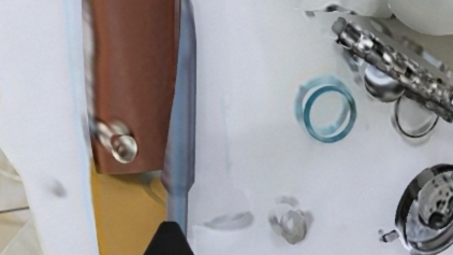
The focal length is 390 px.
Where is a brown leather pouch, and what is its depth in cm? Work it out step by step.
Position in the image: (139, 10)
Endpoints: (83, 69), (178, 61)
Size in the image = √((178 − 83)² + (69 − 61)²) = 95 px
Physical size ≈ 2.7 cm
Distance = focal length × physical size / size in the image = 390 × 2.7 / 95 = 11.1 cm
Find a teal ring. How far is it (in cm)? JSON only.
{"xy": [309, 127], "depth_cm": 11.3}
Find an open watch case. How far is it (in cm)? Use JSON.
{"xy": [424, 225], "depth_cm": 11.5}
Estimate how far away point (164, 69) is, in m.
0.105
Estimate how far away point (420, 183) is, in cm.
11.0
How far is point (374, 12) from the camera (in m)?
0.107
